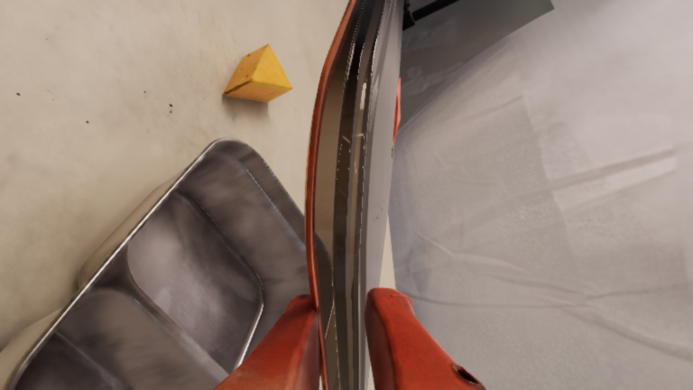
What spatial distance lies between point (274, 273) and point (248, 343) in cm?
5.7

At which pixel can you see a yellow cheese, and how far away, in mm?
(262, 86), 408 mm

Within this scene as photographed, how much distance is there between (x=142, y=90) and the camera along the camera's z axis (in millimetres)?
318

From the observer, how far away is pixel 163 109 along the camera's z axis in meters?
0.331

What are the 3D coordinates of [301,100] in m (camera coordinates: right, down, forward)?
(-0.054, -0.115, 0.539)

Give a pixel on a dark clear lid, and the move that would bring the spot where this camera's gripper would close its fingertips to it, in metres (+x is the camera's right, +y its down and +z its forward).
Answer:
[337,264], offset (-0.001, -0.021, -0.032)

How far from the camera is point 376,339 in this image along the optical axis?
0.333 feet

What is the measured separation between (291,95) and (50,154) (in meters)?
0.306

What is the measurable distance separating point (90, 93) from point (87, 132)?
28 mm

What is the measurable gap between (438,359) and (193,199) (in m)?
0.277

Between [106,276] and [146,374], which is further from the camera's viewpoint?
[146,374]

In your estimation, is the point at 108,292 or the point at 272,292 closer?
the point at 108,292

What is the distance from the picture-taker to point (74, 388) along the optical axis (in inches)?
8.49

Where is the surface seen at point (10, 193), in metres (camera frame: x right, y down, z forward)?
(-0.167, -0.001, 0.220)

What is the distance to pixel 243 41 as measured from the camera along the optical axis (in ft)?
1.517

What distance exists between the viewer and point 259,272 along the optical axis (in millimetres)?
359

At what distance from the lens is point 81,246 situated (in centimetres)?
24.3

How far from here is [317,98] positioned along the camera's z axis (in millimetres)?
93

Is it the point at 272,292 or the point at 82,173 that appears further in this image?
the point at 272,292
